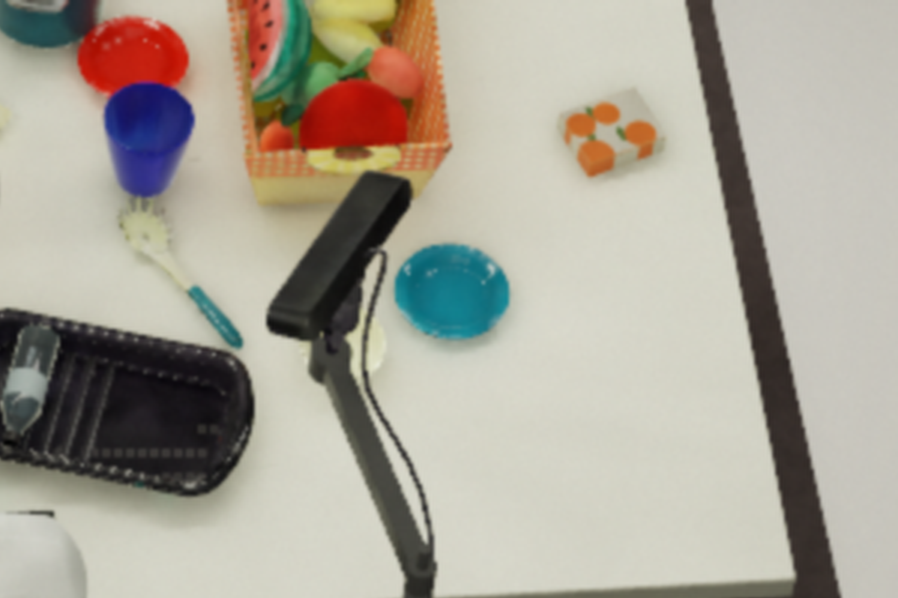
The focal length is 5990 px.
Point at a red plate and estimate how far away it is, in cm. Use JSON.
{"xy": [142, 40], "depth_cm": 522.9}
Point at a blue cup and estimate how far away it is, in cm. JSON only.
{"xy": [163, 130], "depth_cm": 514.2}
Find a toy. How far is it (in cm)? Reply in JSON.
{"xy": [279, 37], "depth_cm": 510.9}
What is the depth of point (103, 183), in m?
5.147
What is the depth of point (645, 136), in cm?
517.3
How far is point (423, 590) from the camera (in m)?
4.384
